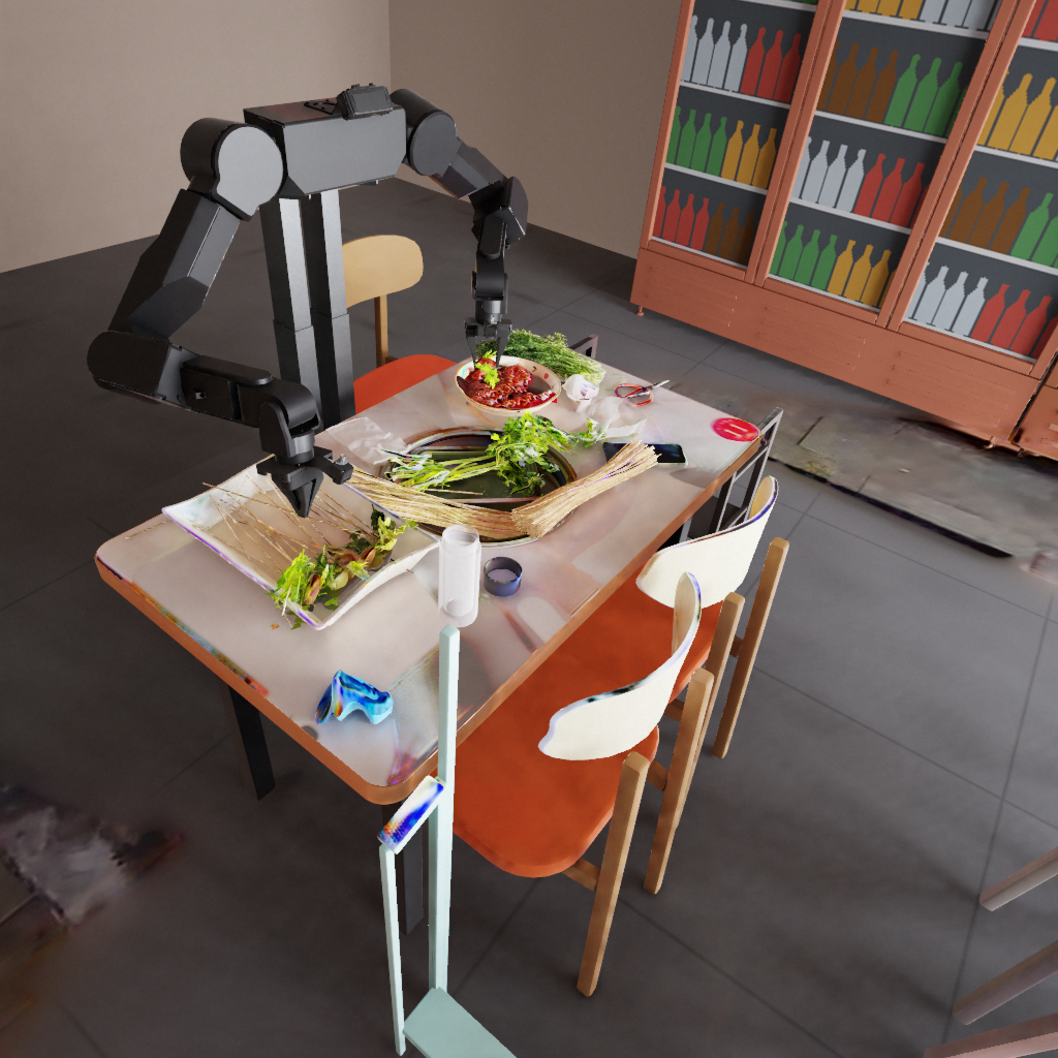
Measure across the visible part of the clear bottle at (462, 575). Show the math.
Actual size ≈ 6.0 cm
Opposite edges: (439, 575), (479, 576)
Size in pixels = sqrt((479 - 439)^2 + (576 - 575)^2) = 40 px
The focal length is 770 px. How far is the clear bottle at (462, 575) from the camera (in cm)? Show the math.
Distance from the camera = focal length * actual size / size in pixels = 770 * 6.0 / 40 = 115.5 cm
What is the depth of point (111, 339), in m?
1.193
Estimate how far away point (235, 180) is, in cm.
119.8
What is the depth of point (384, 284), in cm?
238.9
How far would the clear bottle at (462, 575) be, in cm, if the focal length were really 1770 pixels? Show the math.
Distance from the camera = focal length * actual size / size in pixels = 1770 * 6.0 / 40 = 265.5 cm
